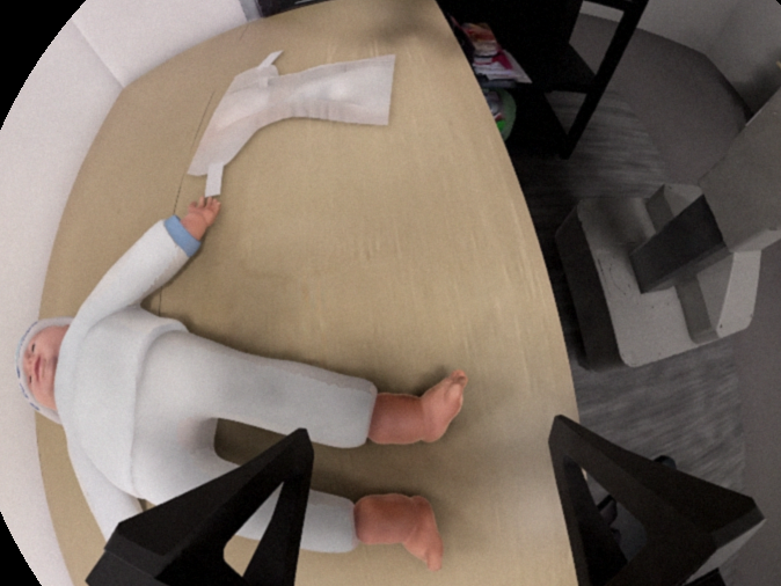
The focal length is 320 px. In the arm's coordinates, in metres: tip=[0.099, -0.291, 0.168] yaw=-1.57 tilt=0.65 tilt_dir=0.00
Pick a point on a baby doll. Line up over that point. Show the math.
Baby doll: pixel (143, 385)
Going straight down, the gripper lands at: (430, 417)
Error right in the image ≈ -0.215 m
Error up in the image ≈ 0.013 m
Image right, in the arm's axes = (cos(yaw), sin(yaw)) = (cos(-1.57), sin(-1.57)) = (0.001, -1.000)
Image up, in the arm's axes = (-sin(yaw), cos(yaw)) = (1.000, 0.001)
Move = error right × image right + error up × image up = -0.215 × (0.001, -1.000) + 0.013 × (1.000, 0.001) = (0.013, 0.215) m
Goal = tip + move = (0.099, -0.291) + (0.013, 0.215) = (0.112, -0.076) m
Length of the move = √(0.013² + 0.215²) = 0.215 m
Lined up before moving (within 0.02 m)? 0.215 ≥ 0.02, so no
